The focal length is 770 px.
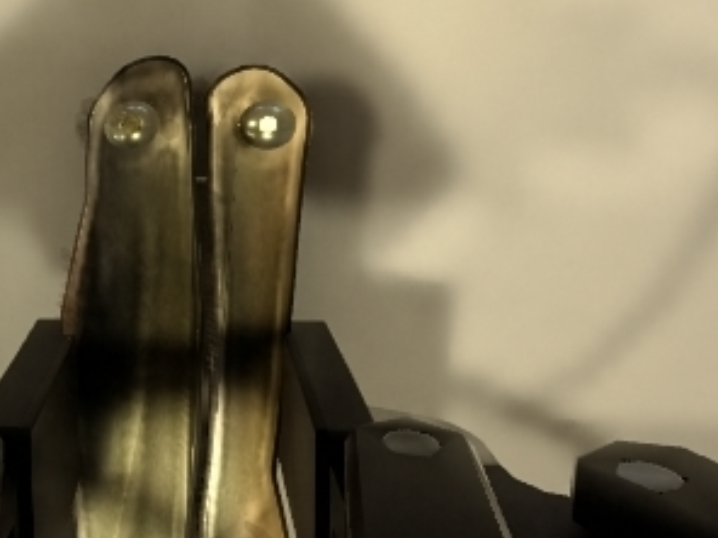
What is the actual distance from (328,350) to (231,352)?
0.014m

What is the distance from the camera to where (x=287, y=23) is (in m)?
0.130

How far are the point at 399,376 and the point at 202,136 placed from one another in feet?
0.192

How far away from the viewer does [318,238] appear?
0.465 ft

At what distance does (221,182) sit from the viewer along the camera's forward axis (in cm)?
10.0

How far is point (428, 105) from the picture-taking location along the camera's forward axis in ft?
0.453

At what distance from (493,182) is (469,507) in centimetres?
8.8

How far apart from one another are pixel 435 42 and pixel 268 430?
0.071m

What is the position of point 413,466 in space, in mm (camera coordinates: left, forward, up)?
(-4, 69, -17)

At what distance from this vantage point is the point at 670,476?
0.072 meters

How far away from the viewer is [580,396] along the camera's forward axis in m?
0.158

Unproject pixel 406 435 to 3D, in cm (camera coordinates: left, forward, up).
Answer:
(-0.4, 7.5, -1.5)

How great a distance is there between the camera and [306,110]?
3.94 inches

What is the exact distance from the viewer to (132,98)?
9.4cm

